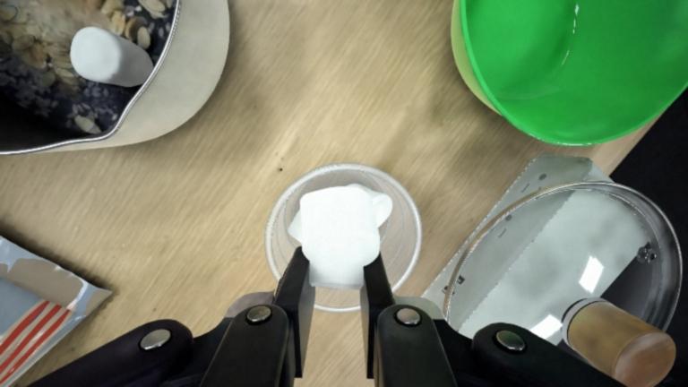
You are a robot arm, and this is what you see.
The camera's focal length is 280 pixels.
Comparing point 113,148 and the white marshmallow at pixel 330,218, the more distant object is point 113,148.
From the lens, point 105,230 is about 0.204 m away.
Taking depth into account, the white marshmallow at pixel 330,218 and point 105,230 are 0.203 m apart.
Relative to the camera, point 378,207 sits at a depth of 0.194 m.
